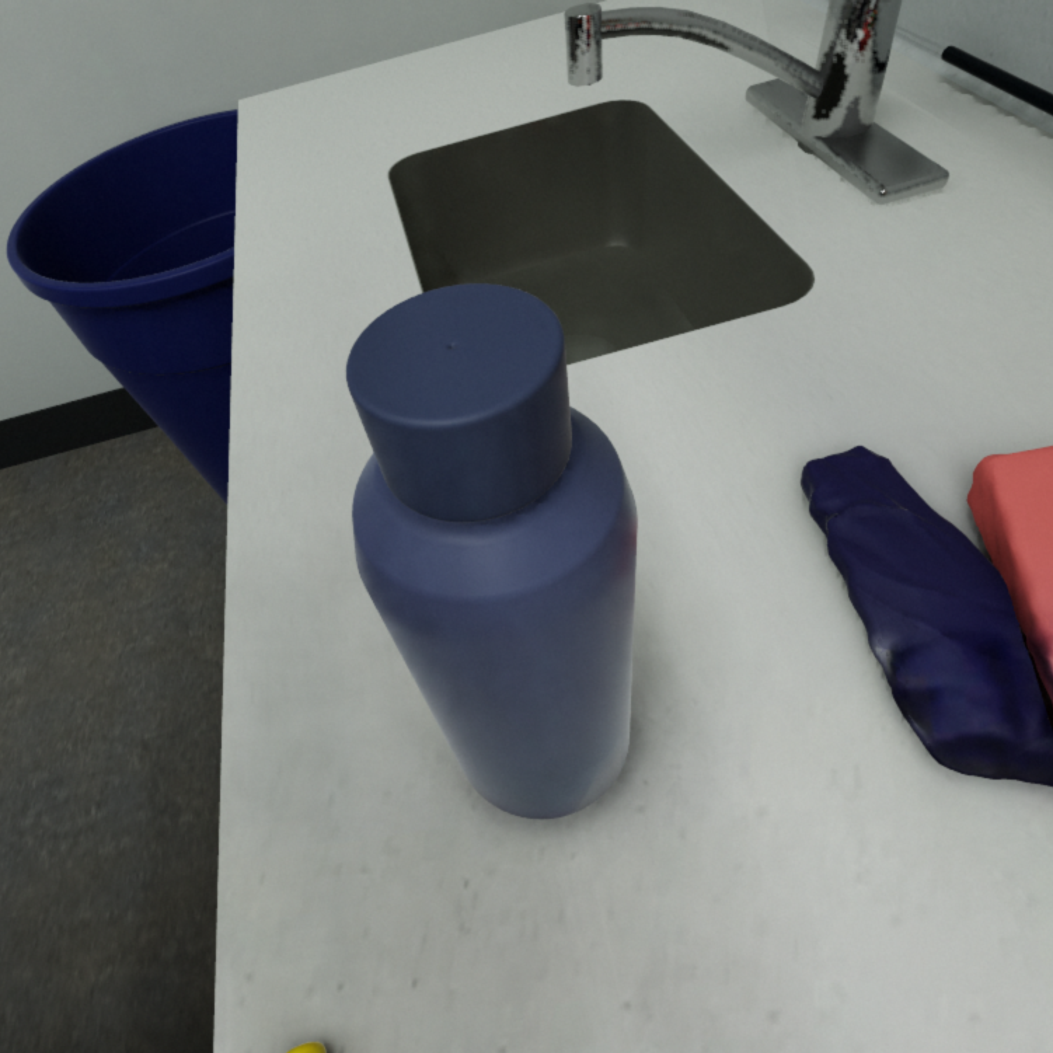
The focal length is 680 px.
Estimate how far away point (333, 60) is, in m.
1.334
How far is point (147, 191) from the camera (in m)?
1.340
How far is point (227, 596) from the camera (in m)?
0.363
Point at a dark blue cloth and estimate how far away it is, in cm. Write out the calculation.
Location: (956, 634)
Edge pixels: (840, 453), (1032, 783)
Apparent size = sqrt((1032 - 840)^2 + (783 - 453)^2) = 382 px
Real size: about 15.3 cm
Distance = focal length * real size / apparent size = 680 * 15.3 / 382 = 27.2 cm
